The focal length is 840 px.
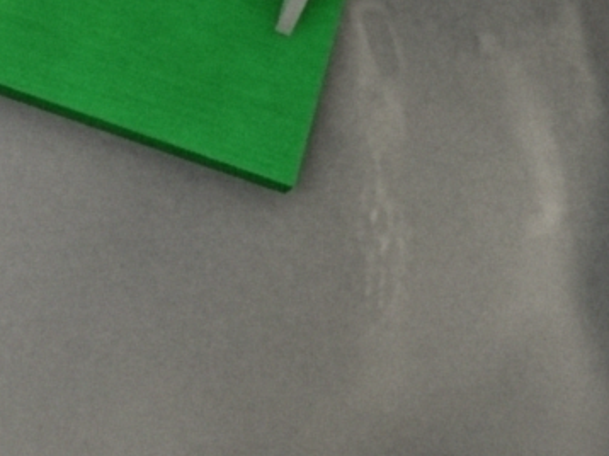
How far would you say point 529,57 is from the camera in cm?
26.4

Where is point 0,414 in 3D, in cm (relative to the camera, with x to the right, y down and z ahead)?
(-7.0, 4.3, 19.7)

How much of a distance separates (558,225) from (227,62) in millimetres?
111

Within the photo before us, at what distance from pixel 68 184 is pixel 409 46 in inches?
4.19

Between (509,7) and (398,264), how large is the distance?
3.68 inches

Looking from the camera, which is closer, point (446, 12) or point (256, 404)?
point (256, 404)

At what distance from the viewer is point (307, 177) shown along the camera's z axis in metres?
0.233

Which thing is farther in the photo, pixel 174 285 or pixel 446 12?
pixel 446 12

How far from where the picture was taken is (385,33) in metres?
0.250

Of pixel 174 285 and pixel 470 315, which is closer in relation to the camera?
pixel 174 285

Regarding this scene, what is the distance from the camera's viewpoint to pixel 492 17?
10.36 inches

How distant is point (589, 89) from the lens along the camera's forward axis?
26.9 centimetres

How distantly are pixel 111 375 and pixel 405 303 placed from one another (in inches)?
3.20

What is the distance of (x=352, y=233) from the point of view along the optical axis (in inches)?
9.19

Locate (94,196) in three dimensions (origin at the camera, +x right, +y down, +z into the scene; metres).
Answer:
(-0.052, -0.008, 0.214)

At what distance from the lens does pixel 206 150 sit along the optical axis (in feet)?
0.710

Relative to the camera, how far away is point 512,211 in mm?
251

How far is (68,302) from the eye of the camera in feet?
0.678

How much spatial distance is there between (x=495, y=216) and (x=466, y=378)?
0.049m

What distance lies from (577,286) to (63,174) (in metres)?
0.151

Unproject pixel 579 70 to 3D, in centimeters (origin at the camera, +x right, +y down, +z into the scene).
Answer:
(8.8, -5.1, 26.9)
